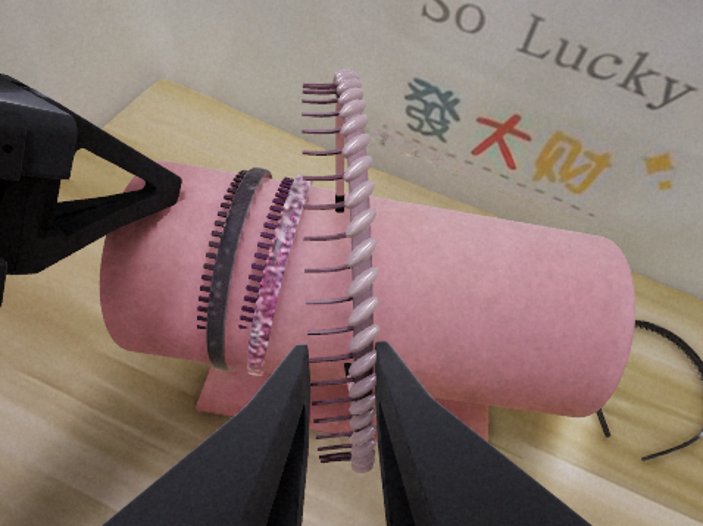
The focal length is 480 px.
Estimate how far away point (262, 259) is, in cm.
23.5
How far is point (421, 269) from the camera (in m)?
0.243
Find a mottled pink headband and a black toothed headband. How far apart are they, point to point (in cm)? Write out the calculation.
Mottled pink headband: at (261, 337), depth ~ 24.0 cm
Black toothed headband: at (219, 276), depth ~ 23.0 cm
Gap across the image ~ 3.5 cm
Depth gap = 24.0 - 23.0 = 1.0 cm
Distance = sqrt(gap across the image**2 + depth gap**2) = sqrt(3.5**2 + 1.0**2) = 3.6 cm
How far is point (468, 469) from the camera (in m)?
0.065
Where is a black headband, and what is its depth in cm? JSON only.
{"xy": [661, 329], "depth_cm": 49.0}
